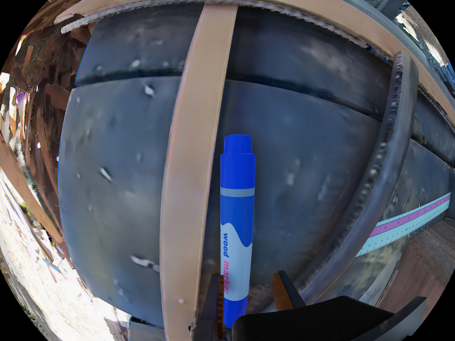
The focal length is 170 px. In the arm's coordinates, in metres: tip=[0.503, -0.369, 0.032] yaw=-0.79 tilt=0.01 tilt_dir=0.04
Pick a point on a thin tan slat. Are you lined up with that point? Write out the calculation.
Thin tan slat: at (184, 209)
Going straight down, the gripper lands at: (247, 280)
Gap right in the picture ≈ -0.037 m
Gap up in the picture ≈ 0.045 m
Picture right, in the arm's axes = (cos(yaw), sin(yaw)) = (cos(-0.79), sin(-0.79)) = (0.704, -0.710)
Picture up, in the arm's axes = (-sin(yaw), cos(yaw)) = (0.710, 0.704)
Move = gap right · picture right + gap up · picture up = -0.037 · (0.704, -0.710) + 0.045 · (0.710, 0.704) = (0.006, 0.058) m
New position = tip + move = (0.503, -0.369) + (0.006, 0.058) = (0.509, -0.311) m
Distance to move = √(0.006² + 0.058²) = 0.058 m
Lined up (within 0.02 m)? 0.058 ≥ 0.02, so no
